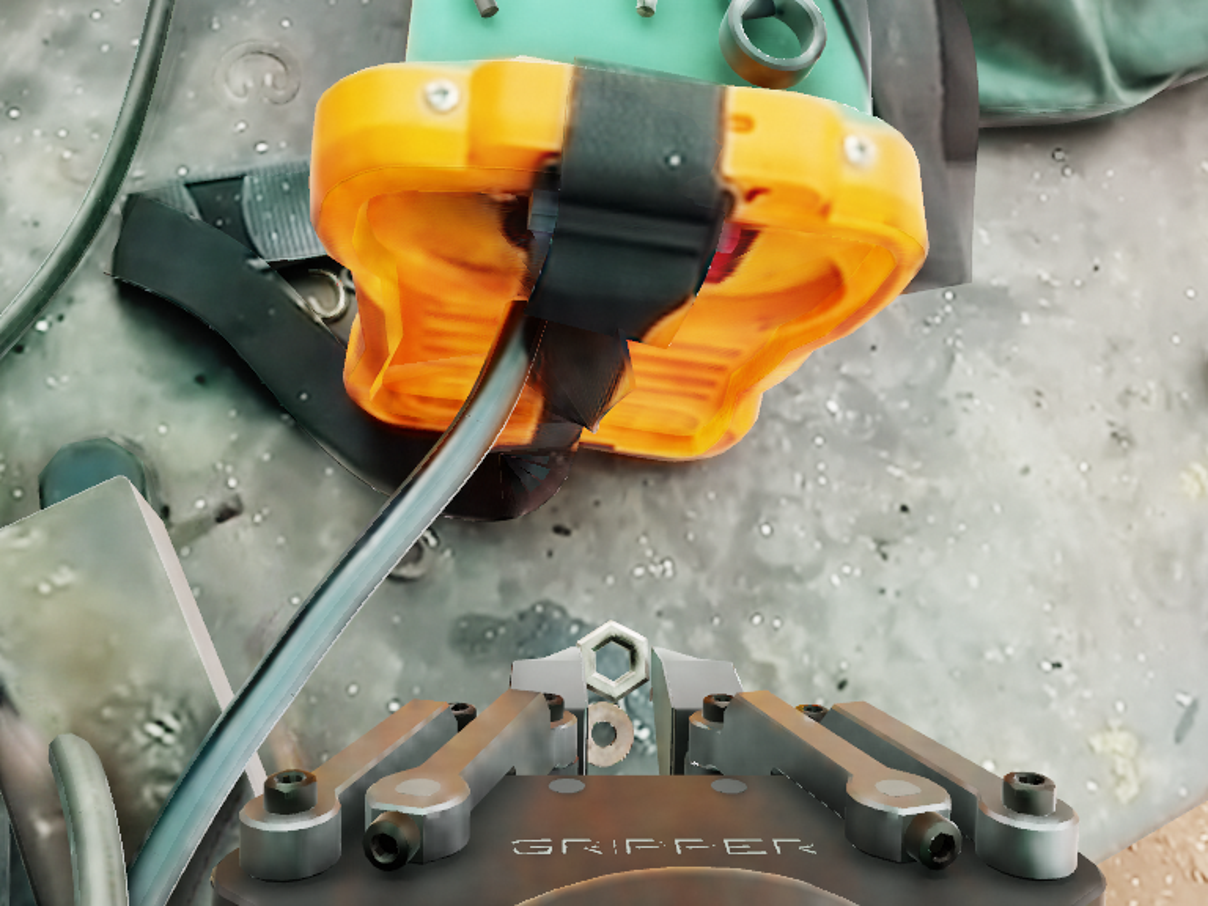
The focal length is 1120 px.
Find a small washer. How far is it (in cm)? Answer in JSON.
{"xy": [611, 758], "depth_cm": 41.8}
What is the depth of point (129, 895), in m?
0.219
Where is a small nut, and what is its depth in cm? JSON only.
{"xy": [636, 642], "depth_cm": 22.6}
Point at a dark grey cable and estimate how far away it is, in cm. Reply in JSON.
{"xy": [25, 315], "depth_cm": 38.0}
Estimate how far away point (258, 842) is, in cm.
11.0
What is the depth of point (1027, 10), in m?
0.498
